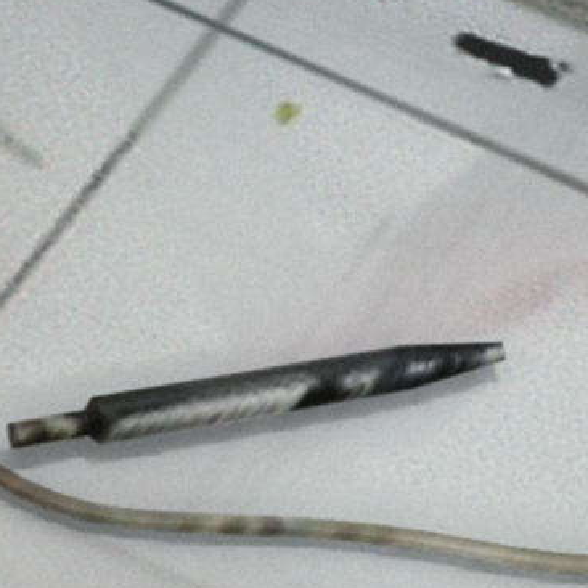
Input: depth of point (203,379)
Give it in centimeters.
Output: 111.7 cm
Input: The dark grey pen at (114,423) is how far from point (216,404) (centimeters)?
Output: 3.1 cm
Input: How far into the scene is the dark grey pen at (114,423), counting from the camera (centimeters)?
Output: 110.6 cm
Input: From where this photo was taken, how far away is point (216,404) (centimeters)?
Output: 111.3 cm
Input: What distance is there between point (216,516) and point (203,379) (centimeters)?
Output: 4.6 cm
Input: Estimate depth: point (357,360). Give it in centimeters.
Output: 112.7 cm
